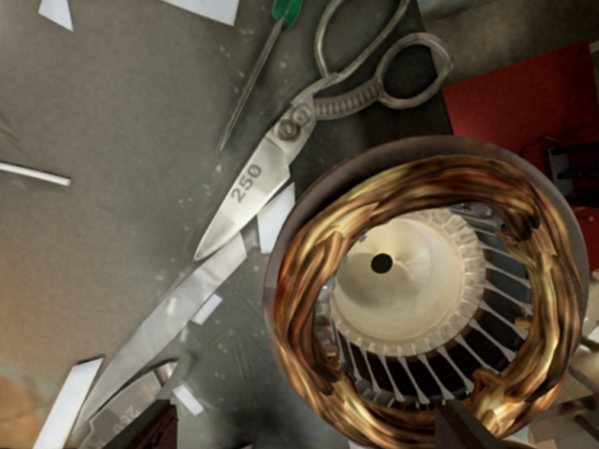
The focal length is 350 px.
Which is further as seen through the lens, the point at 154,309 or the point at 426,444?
the point at 154,309

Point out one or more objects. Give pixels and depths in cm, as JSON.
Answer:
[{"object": "green screwdriver", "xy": [281, 12], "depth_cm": 24.2}, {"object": "wound stator", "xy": [304, 342], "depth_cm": 11.5}, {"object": "insulation offcut", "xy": [72, 401], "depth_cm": 30.5}, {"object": "large steel scissors", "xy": [265, 182], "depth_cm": 26.5}]

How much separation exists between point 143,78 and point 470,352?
11.15 inches

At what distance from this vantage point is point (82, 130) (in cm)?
28.0

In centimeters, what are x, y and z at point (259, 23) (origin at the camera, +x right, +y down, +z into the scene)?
(-2.8, -14.4, 26.3)

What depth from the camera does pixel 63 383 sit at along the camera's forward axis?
310 mm

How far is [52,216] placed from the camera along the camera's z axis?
289 millimetres

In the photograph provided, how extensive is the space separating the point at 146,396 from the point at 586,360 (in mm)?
1497

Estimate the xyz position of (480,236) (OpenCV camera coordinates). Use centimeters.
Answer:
(8.6, 0.6, 16.0)

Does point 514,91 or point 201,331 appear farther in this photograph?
point 514,91

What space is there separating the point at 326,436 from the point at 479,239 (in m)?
0.237

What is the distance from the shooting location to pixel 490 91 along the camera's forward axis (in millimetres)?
833

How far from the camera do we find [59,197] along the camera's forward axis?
0.941 ft

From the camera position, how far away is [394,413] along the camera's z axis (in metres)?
0.134

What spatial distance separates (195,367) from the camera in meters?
0.300

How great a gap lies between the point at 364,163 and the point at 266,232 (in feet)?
0.525

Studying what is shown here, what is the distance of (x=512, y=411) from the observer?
0.409 feet

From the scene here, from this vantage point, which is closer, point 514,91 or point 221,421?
point 221,421
